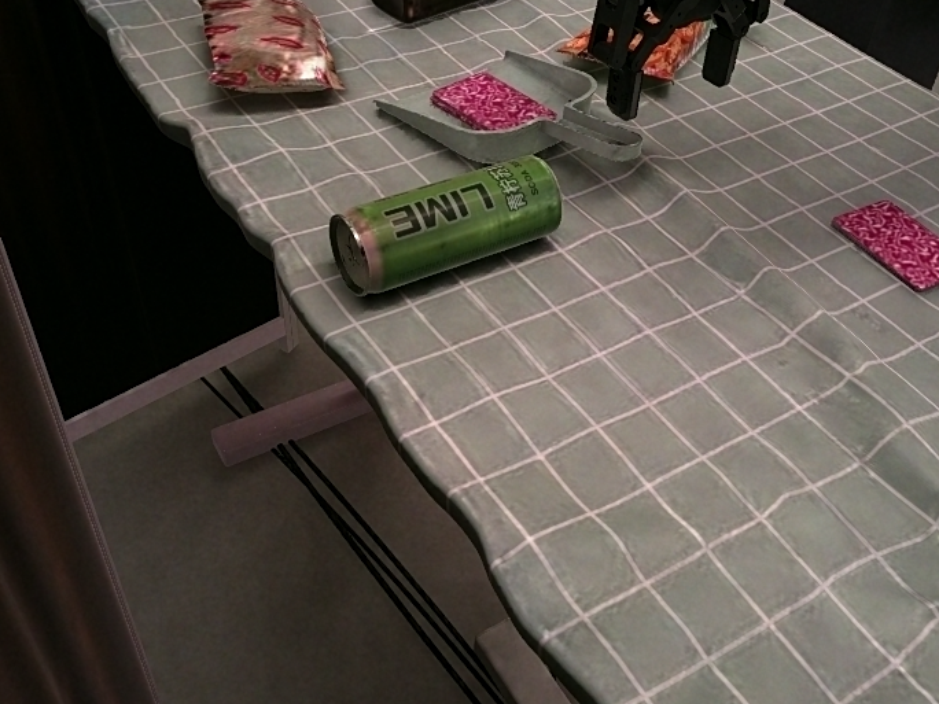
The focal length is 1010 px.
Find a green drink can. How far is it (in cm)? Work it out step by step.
Position in the image: (423, 216)
Edges: (335, 258), (561, 191)
Size in the image = sqrt((561 - 335)^2 + (258 - 191)^2) = 236 px
Actual size: about 15.1 cm
Depth = focal length * actual size / size in the image = 1010 * 15.1 / 236 = 64.6 cm
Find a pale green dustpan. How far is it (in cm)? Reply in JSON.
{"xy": [571, 83], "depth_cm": 81.7}
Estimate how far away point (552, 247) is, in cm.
68.8
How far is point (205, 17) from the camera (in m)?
0.834
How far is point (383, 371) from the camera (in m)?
0.584
